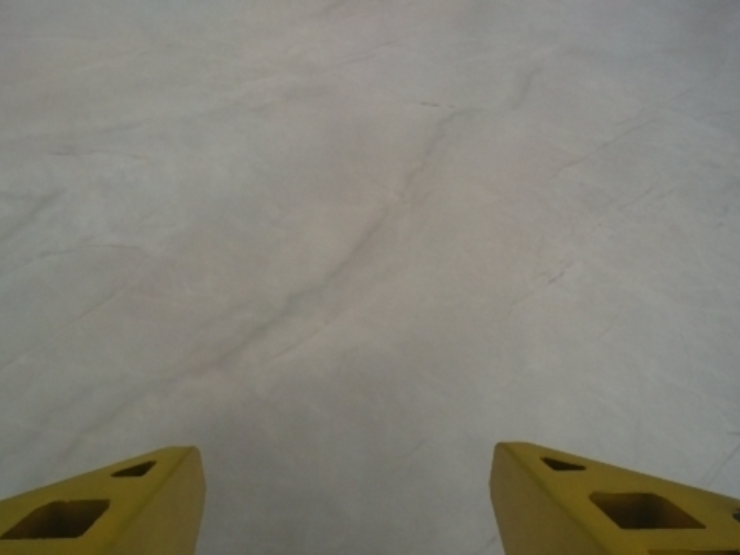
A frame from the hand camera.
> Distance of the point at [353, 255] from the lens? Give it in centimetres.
around 20.2 cm
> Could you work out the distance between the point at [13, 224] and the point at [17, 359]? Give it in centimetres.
around 7.0 cm
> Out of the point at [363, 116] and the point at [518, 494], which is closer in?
the point at [518, 494]
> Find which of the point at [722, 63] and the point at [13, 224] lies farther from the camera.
the point at [722, 63]
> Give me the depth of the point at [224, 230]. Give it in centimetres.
around 20.7 cm
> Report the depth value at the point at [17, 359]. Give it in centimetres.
around 17.3 cm
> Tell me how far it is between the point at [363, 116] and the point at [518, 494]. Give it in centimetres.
around 20.7 cm
